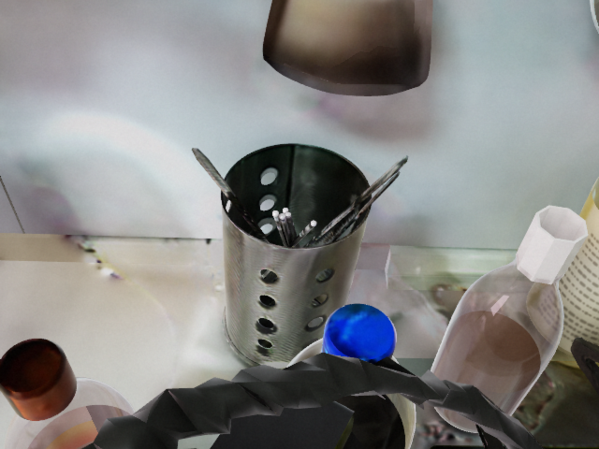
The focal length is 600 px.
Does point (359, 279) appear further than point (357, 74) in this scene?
Yes

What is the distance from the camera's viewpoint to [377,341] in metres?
0.298

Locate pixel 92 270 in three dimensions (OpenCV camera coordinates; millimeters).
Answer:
(-188, 42, 543)

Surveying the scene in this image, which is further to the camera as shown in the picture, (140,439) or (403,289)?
(403,289)

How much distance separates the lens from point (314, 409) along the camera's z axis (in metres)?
0.208

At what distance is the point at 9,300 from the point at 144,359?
13.6 centimetres

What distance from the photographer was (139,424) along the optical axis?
0.079 m

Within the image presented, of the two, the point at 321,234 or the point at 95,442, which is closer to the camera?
the point at 95,442

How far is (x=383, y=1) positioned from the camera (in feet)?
1.128

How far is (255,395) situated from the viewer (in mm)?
88

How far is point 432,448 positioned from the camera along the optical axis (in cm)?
44.9

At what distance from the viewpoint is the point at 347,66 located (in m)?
0.351

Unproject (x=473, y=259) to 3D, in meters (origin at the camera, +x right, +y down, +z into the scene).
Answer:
(0.156, 0.032, 0.539)

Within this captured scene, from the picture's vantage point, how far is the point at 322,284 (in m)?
0.398

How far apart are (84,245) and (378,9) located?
33.3cm

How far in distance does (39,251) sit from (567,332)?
0.458 meters

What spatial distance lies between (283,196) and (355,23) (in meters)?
0.161
